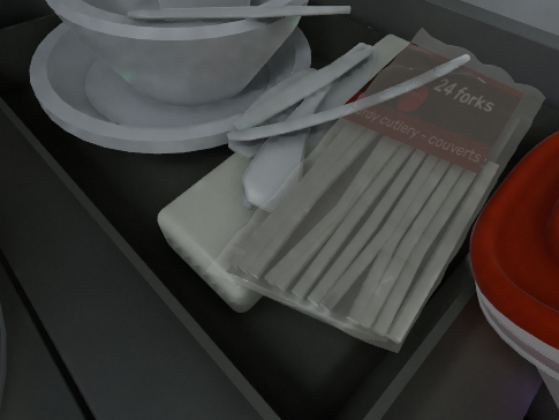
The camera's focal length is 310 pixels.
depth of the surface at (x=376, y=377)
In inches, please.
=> about 5.1 inches
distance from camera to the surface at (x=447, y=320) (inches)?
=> about 4.8 inches
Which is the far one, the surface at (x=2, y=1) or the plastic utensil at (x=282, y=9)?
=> the surface at (x=2, y=1)
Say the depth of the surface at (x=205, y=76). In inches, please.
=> about 7.1 inches
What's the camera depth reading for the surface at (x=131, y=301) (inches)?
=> about 6.4 inches
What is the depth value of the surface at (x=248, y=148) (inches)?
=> about 6.8 inches
